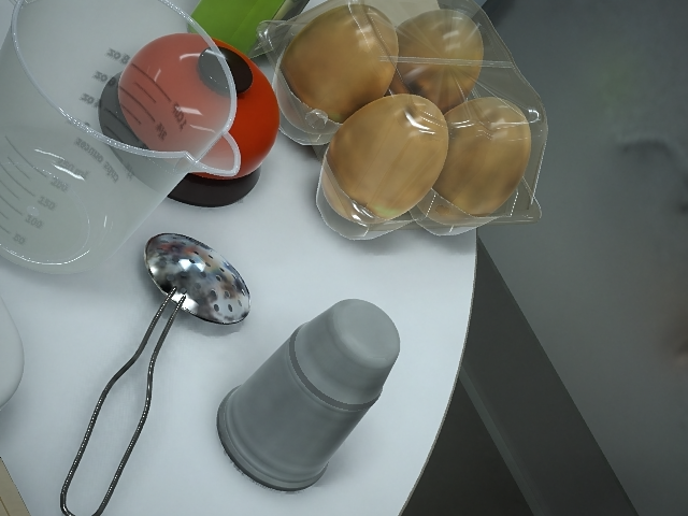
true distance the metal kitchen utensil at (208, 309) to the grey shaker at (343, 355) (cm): 8.1
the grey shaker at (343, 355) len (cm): 7.9
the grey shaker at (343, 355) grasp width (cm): 3.9
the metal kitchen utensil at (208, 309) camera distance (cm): 67.5
